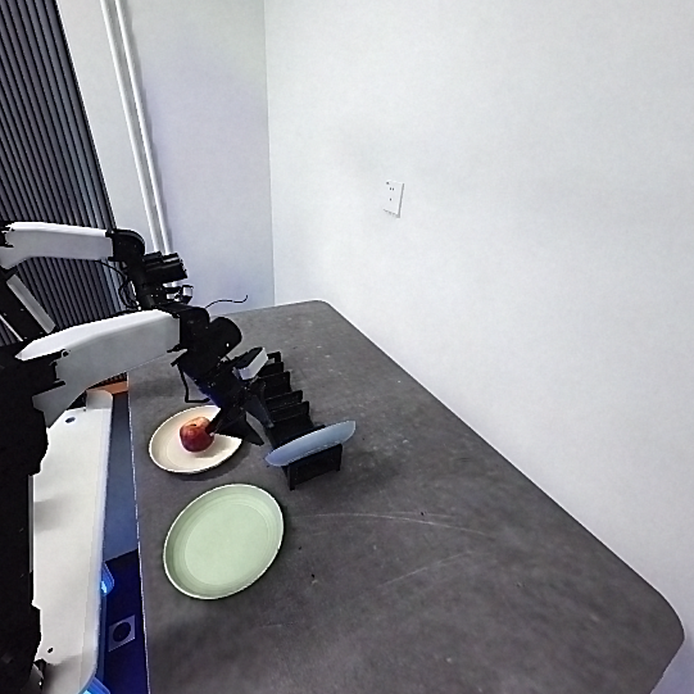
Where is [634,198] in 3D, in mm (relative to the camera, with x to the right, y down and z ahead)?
(442, -230, 510)

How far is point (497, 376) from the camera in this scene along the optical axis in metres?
0.81

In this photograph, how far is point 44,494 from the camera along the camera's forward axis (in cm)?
66.9

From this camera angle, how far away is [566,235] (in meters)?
0.60

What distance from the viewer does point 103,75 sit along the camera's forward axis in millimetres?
1314

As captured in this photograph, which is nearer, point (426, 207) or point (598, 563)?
point (598, 563)

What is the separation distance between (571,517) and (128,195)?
6.483 ft

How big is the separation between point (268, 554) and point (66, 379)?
43.4cm

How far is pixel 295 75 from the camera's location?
1331 millimetres

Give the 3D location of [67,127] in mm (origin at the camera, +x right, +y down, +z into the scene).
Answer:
(-1165, -918, 1419)

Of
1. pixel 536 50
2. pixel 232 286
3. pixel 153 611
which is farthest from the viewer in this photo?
pixel 232 286

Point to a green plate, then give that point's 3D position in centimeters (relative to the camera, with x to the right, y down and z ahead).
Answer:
(221, 557), at (-21.6, 36.0, 59.5)

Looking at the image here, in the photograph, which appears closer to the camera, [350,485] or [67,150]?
[350,485]

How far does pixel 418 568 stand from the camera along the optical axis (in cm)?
60.5

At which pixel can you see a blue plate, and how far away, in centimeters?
(296, 453), 62.8 centimeters

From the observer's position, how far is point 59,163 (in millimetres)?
1462

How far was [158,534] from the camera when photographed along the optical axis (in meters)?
0.62

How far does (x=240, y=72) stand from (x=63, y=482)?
172.1 centimetres

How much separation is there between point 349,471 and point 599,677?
0.49 m
